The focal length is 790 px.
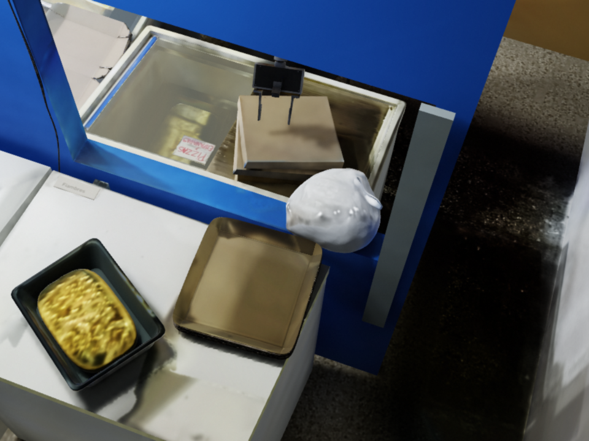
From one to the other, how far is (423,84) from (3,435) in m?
2.270

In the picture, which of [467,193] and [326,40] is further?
[467,193]

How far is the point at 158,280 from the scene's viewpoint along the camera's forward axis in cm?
243.3

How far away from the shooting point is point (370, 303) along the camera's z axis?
2.673m

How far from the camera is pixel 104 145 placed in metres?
2.667

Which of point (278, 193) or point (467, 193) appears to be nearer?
point (278, 193)

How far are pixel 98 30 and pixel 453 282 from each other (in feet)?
6.025

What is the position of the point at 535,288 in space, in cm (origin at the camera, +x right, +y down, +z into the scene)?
(108.5, 30.5, 351.0)

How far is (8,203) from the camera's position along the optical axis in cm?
255.8

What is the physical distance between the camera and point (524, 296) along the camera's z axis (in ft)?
11.439

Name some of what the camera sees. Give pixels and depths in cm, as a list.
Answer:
- brown cardboard box (238, 165): 259.7 cm
- white plastic bag (333, 209): 237.9 cm

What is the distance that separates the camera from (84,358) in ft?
7.306

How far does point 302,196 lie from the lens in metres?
2.444

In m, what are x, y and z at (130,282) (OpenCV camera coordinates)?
(-0.475, 0.179, 2.308)

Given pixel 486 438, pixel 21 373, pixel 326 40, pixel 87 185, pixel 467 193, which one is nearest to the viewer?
pixel 326 40

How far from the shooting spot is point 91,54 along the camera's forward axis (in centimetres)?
302.6

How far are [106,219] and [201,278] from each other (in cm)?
38.9

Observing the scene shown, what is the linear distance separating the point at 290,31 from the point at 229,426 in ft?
3.638
